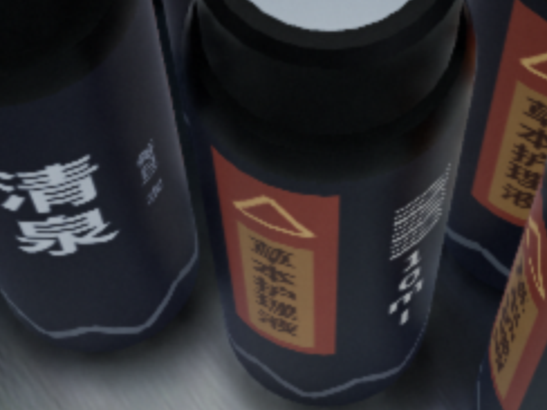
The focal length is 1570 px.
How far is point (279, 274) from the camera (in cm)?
19.7
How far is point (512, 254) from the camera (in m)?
0.24
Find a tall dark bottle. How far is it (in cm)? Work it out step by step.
Location: (317, 305)
Opposite edges: (202, 198), (450, 204)
Span in the image = √((450 - 202)² + (204 - 198)²) = 248 px
Real span ≈ 3.1 cm
Depth = focal length × real span / span in the image = 1570 × 3.1 / 248 = 19.6 cm
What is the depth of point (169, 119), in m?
0.21
